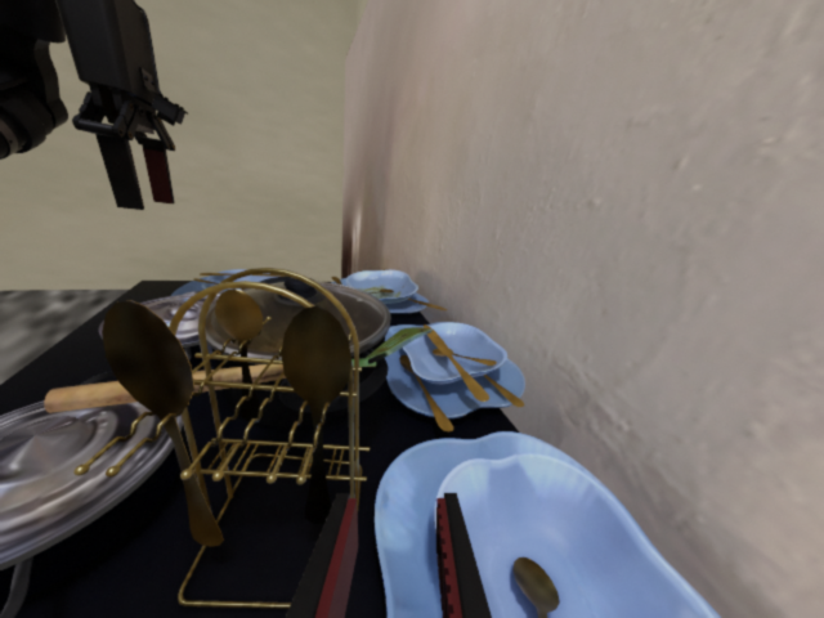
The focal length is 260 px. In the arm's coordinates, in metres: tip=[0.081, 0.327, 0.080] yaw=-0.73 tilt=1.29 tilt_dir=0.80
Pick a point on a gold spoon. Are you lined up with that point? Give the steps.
Gold spoon: at (524, 568)
Where the gripper would land if lowered straight down: below the image
Gap right in the image ≈ 0.122 m
Gap up in the image ≈ 0.053 m
Image right, in the arm's axes = (cos(yaw), sin(yaw)) = (cos(-0.73), sin(-0.73)) = (0.745, -0.667)
Image up, in the arm's axes = (-sin(yaw), cos(yaw)) = (0.667, 0.745)
Move = gap right · image right + gap up · image up = 0.122 · (0.745, -0.667) + 0.053 · (0.667, 0.745) = (0.126, -0.042) m
Goal = tip + move = (0.081, 0.327) + (0.126, -0.042) = (0.207, 0.285) m
Distance to move = √(0.126² + (-0.042)²) = 0.133 m
Lined up (within 0.02 m)? 0.133 ≥ 0.02, so no
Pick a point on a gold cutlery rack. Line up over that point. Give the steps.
Gold cutlery rack: at (225, 473)
Where the gripper would land if lowered straight down: below the image
Gap right in the image ≈ -0.116 m
Gap up in the image ≈ 0.067 m
Image right, in the arm's axes = (cos(yaw), sin(yaw)) = (cos(-0.73), sin(-0.73)) = (0.745, -0.667)
Image up, in the arm's axes = (-sin(yaw), cos(yaw)) = (0.667, 0.745)
Move = gap right · image right + gap up · image up = -0.116 · (0.745, -0.667) + 0.067 · (0.667, 0.745) = (-0.042, 0.127) m
Goal = tip + move = (0.081, 0.327) + (-0.042, 0.127) = (0.039, 0.454) m
Distance to move = √((-0.042)² + 0.127²) = 0.134 m
Lined up to begin with (within 0.02 m)? 0.134 ≥ 0.02, so no
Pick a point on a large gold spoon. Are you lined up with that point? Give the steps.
Large gold spoon: at (169, 386)
Where the gripper would land if lowered straight down: below the image
Gap right in the image ≈ -0.116 m
Gap up in the image ≈ 0.046 m
Image right, in the arm's axes = (cos(yaw), sin(yaw)) = (cos(-0.73), sin(-0.73)) = (0.745, -0.667)
Image up, in the arm's axes = (-sin(yaw), cos(yaw)) = (0.667, 0.745)
Move = gap right · image right + gap up · image up = -0.116 · (0.745, -0.667) + 0.046 · (0.667, 0.745) = (-0.056, 0.112) m
Goal = tip + move = (0.081, 0.327) + (-0.056, 0.112) = (0.025, 0.439) m
Distance to move = √((-0.056)² + 0.112²) = 0.125 m
Lined up (within 0.02 m)? 0.125 ≥ 0.02, so no
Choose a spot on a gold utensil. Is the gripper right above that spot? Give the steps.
Gold utensil: at (444, 426)
Where the gripper would land if lowered straight down: below the image
Gap right in the image ≈ 0.066 m
Gap up in the image ≈ 0.176 m
Image right, in the arm's axes = (cos(yaw), sin(yaw)) = (cos(-0.73), sin(-0.73)) = (0.745, -0.667)
Image up, in the arm's axes = (-sin(yaw), cos(yaw)) = (0.667, 0.745)
Move = gap right · image right + gap up · image up = 0.066 · (0.745, -0.667) + 0.176 · (0.667, 0.745) = (0.167, 0.087) m
Goal = tip + move = (0.081, 0.327) + (0.167, 0.087) = (0.248, 0.414) m
Distance to move = √(0.167² + 0.087²) = 0.188 m
Lined up (within 0.02 m)? 0.188 ≥ 0.02, so no
